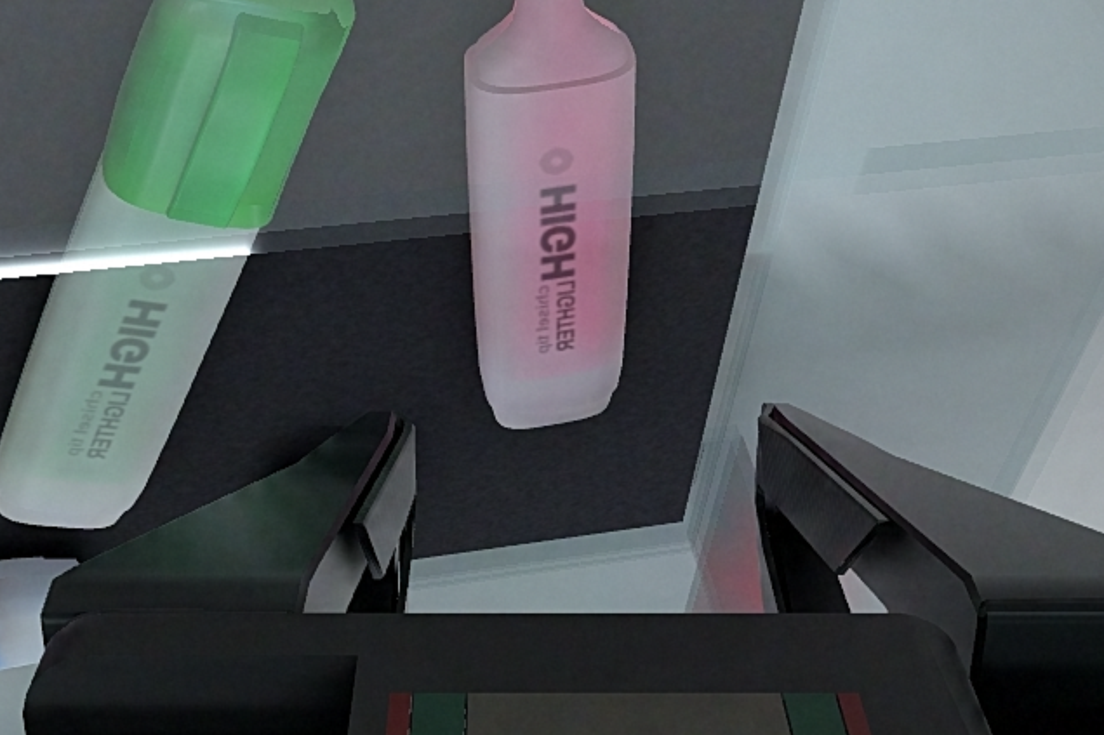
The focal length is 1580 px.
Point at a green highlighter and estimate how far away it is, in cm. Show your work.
Location: (89, 459)
Edge pixels: (31, 346), (179, 409)
Size in the image = sqrt((179 - 31)^2 + (409 - 346)^2) = 161 px
Actual size: about 2.5 cm
Depth = focal length * actual size / size in the image = 1580 * 2.5 / 161 = 24.5 cm
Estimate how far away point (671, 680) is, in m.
0.113
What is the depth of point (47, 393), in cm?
24.0
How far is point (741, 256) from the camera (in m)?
0.268
